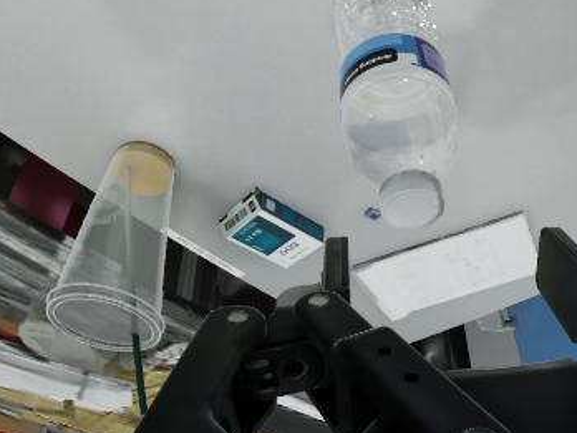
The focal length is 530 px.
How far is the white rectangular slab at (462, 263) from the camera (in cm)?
65.9
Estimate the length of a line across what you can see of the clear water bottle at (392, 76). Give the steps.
Physical span ≈ 5.8 cm
Edges: (340, 87), (445, 66)
Apparent span = sqrt((445 - 340)^2 + (87 - 66)^2) = 107 px
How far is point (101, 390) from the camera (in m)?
0.701
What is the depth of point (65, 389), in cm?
70.3
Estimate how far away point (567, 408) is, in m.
0.085
